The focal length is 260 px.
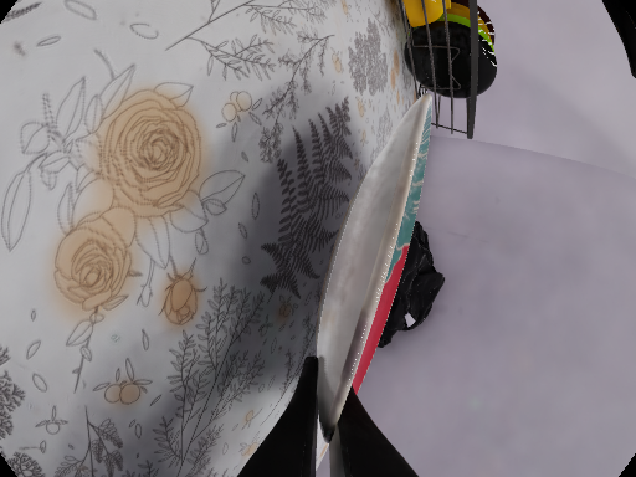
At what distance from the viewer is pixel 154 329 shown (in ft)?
0.27

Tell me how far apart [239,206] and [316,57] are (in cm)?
11.0

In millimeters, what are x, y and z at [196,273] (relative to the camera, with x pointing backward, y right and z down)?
(-98, -49, 14)

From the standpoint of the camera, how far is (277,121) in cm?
12.5

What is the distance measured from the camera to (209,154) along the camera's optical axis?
0.09 m

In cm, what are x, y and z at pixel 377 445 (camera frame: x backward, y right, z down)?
(-6.3, 1.8, 6.4)

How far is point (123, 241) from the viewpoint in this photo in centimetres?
6.8

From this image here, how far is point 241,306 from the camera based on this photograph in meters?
0.13

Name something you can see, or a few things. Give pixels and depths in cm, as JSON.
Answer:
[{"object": "dish rack", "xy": [472, 103], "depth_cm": 31.4}, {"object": "large red teal plate", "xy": [358, 311], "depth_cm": 6.4}]

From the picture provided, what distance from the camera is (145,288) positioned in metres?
0.08

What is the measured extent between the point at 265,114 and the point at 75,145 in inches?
3.40

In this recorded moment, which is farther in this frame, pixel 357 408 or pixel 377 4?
pixel 377 4

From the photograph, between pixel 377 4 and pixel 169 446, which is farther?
pixel 377 4

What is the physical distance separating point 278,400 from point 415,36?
1.556 feet

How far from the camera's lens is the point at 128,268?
0.232ft

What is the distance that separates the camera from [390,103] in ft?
1.00

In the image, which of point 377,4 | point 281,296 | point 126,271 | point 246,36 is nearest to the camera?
point 126,271
